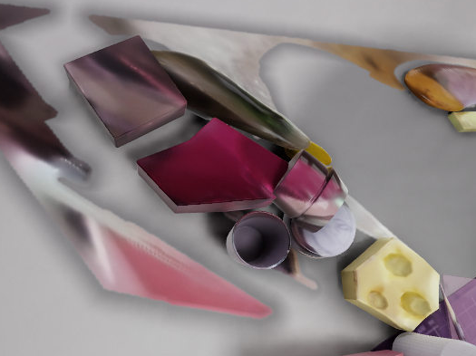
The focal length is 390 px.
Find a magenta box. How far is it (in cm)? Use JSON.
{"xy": [252, 169], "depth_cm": 26.3}
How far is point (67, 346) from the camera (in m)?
0.245
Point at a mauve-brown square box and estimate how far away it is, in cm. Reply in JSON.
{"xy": [120, 109], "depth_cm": 26.6}
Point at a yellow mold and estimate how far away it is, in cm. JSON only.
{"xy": [390, 287], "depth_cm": 27.0}
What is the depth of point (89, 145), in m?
0.279
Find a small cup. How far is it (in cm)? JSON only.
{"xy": [248, 248], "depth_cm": 27.5}
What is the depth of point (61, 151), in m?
0.275
